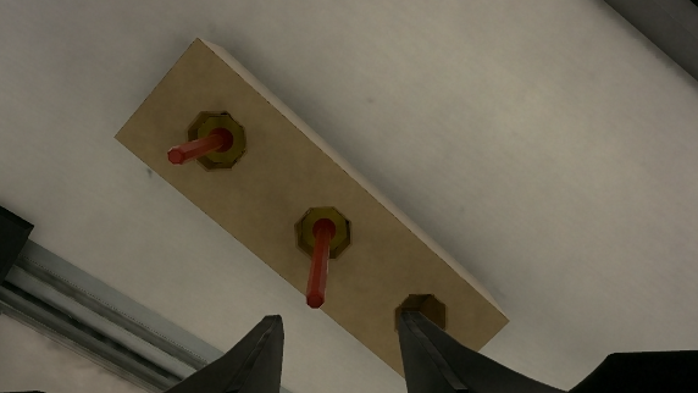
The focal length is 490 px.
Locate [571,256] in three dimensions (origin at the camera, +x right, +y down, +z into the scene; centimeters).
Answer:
(12.6, 3.4, 27.1)

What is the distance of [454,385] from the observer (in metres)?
0.084

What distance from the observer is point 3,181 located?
25.8 cm

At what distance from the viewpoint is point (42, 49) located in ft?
0.803

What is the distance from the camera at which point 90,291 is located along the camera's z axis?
289mm

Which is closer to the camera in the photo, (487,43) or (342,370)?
(487,43)

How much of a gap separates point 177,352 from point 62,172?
12.8 cm

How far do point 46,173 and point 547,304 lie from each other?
0.282 metres

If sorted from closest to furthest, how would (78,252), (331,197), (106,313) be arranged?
1. (331,197)
2. (78,252)
3. (106,313)

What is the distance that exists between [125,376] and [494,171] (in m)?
0.236

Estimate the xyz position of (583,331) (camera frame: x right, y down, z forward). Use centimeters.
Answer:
(13.8, 7.9, 28.0)

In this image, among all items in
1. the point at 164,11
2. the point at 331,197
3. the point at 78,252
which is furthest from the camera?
the point at 78,252

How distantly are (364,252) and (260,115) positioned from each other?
0.076 metres

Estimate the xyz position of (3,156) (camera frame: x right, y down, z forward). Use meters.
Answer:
(-0.178, -0.020, 0.255)

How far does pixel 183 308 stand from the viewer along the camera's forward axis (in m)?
0.274

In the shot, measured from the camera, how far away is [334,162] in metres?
0.213

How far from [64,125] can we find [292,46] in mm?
123

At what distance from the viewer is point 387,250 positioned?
22.2 centimetres

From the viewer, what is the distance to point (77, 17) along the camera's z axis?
0.242m

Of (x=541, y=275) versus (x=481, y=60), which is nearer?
(x=481, y=60)

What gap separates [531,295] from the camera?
0.275 metres

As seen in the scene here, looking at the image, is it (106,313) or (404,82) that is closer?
(404,82)

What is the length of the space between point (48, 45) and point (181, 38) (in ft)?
0.214
